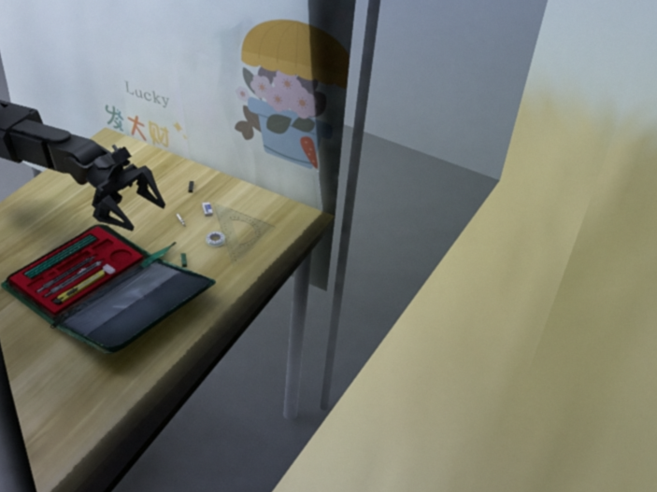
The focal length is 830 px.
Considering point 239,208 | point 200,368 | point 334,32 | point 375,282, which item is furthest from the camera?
point 375,282

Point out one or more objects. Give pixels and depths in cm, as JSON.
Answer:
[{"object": "clear set square", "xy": [233, 215], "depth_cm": 197.0}]

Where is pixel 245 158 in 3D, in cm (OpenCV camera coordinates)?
(-20.5, -21.6, 203.9)

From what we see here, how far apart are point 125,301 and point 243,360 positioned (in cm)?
96.1

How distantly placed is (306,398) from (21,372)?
3.643ft

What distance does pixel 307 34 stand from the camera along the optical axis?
68.46 inches

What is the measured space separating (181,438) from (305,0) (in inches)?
51.14

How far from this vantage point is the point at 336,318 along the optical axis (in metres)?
2.24

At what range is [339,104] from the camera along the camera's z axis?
1804 millimetres

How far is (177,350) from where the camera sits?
1631 millimetres

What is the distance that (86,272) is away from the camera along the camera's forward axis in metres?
1.76

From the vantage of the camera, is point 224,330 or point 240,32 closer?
point 224,330

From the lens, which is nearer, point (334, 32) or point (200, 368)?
point (200, 368)

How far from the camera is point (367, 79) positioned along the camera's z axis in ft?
5.83

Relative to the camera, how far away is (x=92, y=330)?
5.304 ft

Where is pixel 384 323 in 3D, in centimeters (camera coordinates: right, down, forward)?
(18.7, 26.0, 278.8)

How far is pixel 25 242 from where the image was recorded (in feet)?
6.03

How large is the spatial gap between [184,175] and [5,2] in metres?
0.66
